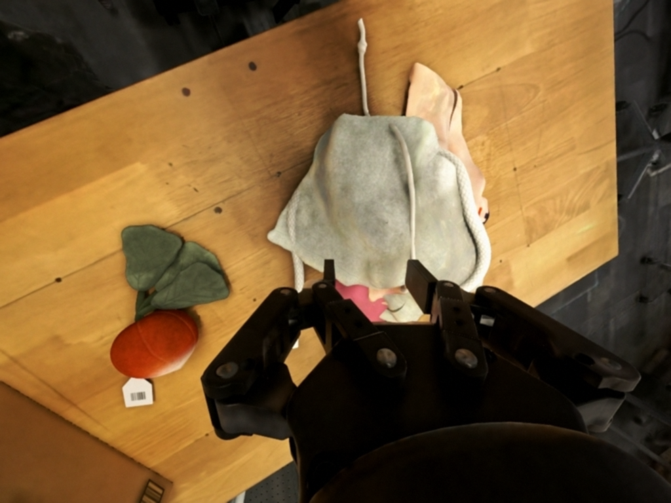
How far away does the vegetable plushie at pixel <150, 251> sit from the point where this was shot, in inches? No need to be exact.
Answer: ~11 inches
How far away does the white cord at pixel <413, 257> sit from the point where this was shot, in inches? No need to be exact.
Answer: ~10 inches
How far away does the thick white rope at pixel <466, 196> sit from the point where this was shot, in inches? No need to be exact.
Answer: ~10 inches
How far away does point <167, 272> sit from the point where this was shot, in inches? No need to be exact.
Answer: ~11 inches
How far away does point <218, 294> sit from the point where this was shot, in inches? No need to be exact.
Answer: ~12 inches
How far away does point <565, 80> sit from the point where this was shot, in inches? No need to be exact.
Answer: ~15 inches
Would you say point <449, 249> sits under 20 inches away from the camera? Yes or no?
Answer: yes
